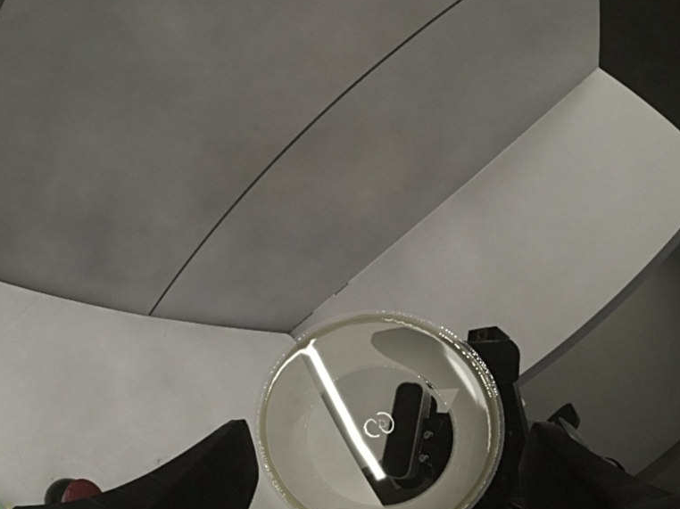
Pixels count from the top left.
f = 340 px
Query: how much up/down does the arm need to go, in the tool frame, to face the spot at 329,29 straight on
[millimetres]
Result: Nudge it 266 mm up.
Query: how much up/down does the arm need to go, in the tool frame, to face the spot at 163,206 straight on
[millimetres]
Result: Nudge it 68 mm up.
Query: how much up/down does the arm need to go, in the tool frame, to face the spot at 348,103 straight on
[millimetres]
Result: Nudge it 198 mm up.
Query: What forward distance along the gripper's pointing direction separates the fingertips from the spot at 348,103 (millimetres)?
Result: Looks like 369 mm.
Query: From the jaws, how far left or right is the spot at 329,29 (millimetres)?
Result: I'd say 67 mm left.
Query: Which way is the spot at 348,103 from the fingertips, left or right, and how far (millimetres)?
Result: It's 54 mm left.
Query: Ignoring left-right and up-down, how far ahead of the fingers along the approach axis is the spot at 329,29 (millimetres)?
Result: 282 mm from the fingertips.
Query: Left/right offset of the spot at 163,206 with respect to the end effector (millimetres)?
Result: About 299 mm left.
